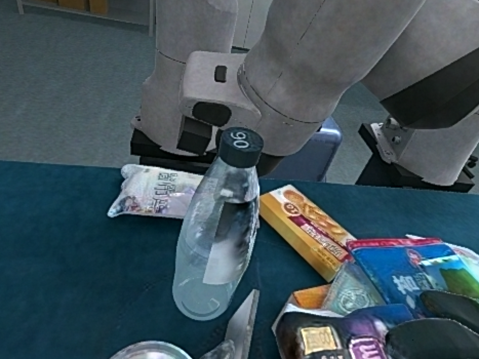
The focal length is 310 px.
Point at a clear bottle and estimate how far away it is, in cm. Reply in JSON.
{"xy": [232, 212], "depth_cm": 22.4}
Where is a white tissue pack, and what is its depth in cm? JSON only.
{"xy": [135, 198], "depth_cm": 39.0}
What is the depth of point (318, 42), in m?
0.20
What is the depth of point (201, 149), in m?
0.28
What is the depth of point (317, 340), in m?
0.21
